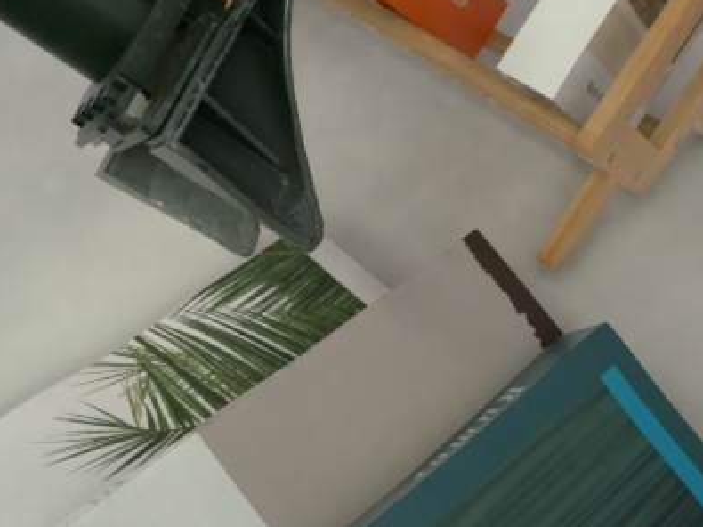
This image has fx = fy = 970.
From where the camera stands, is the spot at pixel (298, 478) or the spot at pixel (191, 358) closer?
the spot at pixel (298, 478)

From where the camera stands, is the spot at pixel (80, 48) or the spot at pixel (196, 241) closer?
the spot at pixel (80, 48)

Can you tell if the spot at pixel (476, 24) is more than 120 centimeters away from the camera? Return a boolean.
false

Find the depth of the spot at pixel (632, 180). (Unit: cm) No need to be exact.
64 centimeters

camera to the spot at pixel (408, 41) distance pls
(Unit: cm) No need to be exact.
64 centimeters

